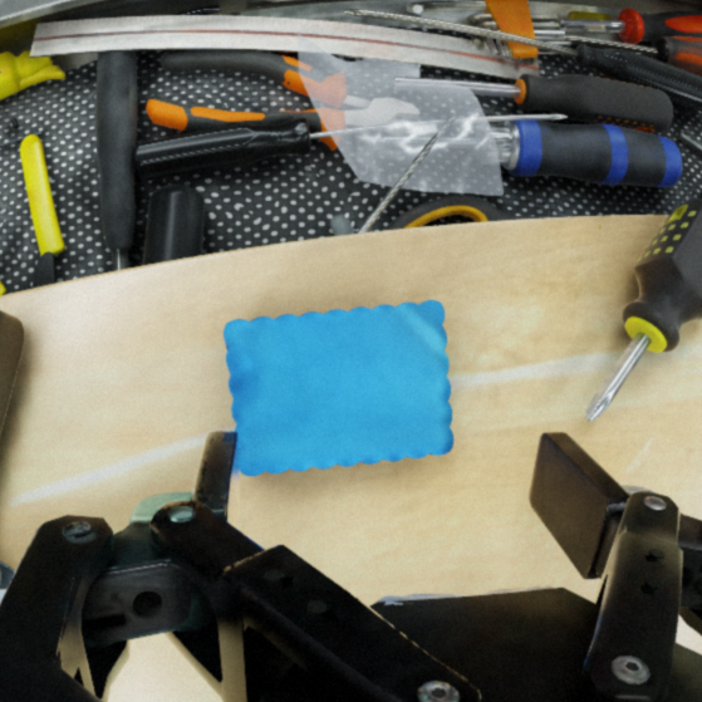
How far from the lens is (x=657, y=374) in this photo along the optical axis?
0.715 ft

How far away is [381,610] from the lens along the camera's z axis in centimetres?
8.5

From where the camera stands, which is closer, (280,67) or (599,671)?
(599,671)

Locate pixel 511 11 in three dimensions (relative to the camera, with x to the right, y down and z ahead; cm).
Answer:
(10.2, -22.0, 35.1)

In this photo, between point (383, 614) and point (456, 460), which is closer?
point (383, 614)

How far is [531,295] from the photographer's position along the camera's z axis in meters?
0.21

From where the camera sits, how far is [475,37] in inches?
13.55

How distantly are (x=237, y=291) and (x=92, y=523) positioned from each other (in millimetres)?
117

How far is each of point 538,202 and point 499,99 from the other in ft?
0.23

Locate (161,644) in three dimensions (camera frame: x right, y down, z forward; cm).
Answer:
(-6.6, 10.0, 18.9)

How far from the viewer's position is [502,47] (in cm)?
34.8

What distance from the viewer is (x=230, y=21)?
12.64 inches

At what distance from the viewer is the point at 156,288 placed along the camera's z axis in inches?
7.91

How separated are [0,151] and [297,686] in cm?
36.2

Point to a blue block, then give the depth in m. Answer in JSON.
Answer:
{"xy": [392, 358], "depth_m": 0.177}

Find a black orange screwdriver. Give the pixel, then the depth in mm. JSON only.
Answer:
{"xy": [642, 106], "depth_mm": 333}

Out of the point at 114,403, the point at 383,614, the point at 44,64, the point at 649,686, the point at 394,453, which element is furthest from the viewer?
the point at 44,64

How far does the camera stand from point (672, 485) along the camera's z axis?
0.704 feet

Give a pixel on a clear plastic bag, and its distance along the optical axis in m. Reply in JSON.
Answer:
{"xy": [411, 113], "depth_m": 0.317}

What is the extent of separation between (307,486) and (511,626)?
4.89 inches
